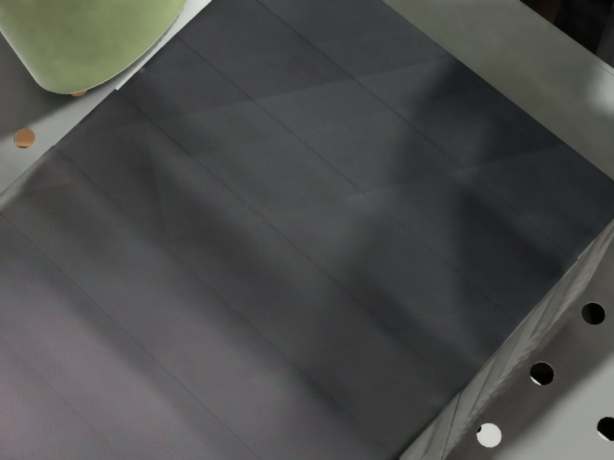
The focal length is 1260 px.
- Could you estimate how far the surface at (57, 172) is from the camera?
A: 30.4 centimetres
B: 14.9 centimetres
C: 127.5 centimetres
D: 62.3 centimetres
- A: 30.4 centimetres
- camera to the surface at (396, 393) distance pls
A: 54.2 centimetres
B: 28.1 centimetres
- B: 28.1 centimetres
- Report the depth value at the surface at (175, 442).
A: 40.7 centimetres
B: 13.3 centimetres
C: 28.0 centimetres
D: 19.3 centimetres
- C: 28.0 centimetres
- What's the 3D distance the surface at (470, 114) to the surface at (384, 115)?
A: 3.9 centimetres
B: 7.3 centimetres
C: 2.1 centimetres
D: 13.7 centimetres
- C: 2.1 centimetres
- How far is the surface at (384, 115) from where the picture was taken?
A: 57.2 centimetres
B: 30.5 centimetres
- B: 30.5 centimetres
- What is the Euclidean distance between the surface at (175, 442) and the surface at (396, 393)?
A: 3.1 centimetres
B: 8.3 centimetres
C: 5.1 centimetres
- C: 5.1 centimetres
- In the actual world, the surface at (438, 270) is how far from the surface at (389, 408)?
A: 3.4 centimetres
B: 5.0 centimetres
- A: 3.4 centimetres
